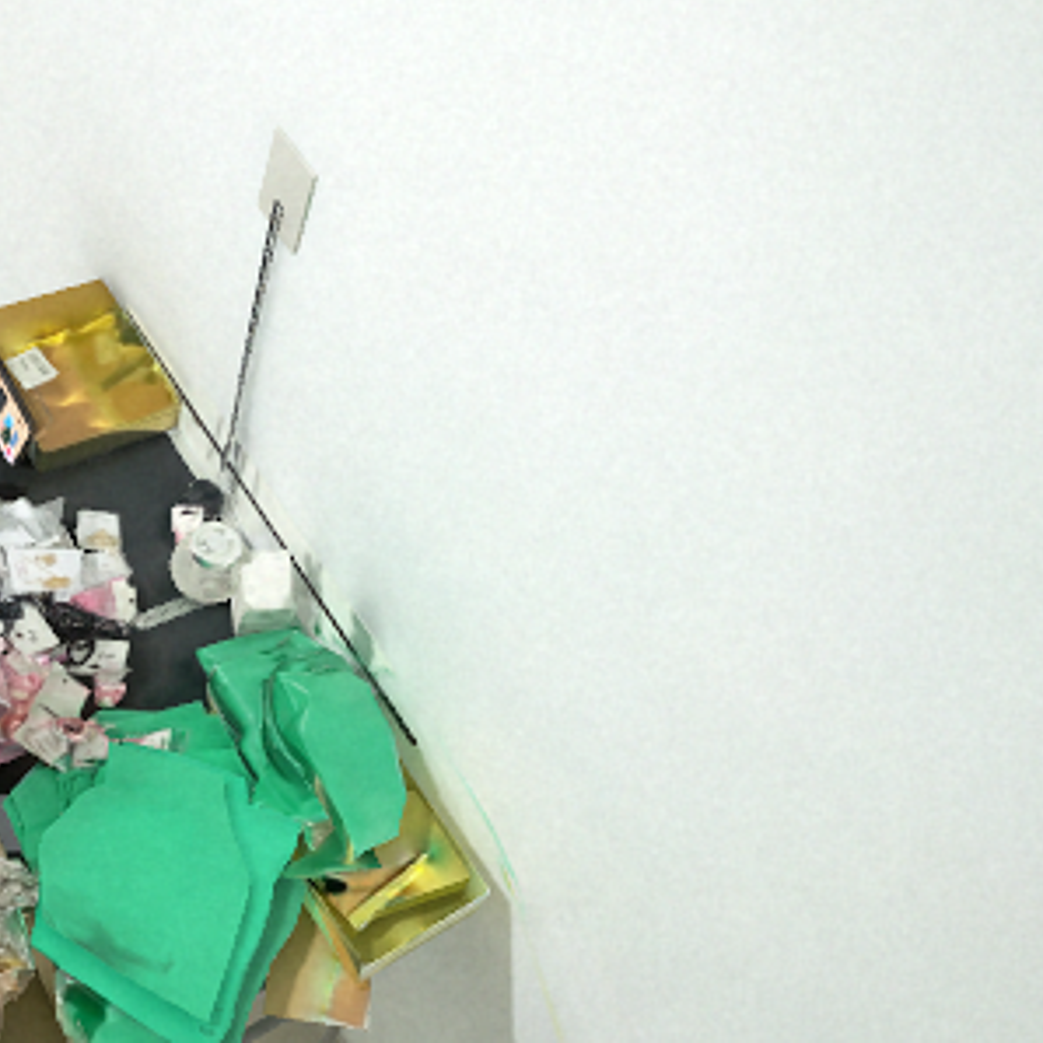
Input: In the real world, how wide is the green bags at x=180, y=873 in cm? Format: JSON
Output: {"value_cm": 22}
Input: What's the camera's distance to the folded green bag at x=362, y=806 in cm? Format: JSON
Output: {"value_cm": 193}
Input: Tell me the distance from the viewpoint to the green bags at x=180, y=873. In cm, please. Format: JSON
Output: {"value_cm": 186}
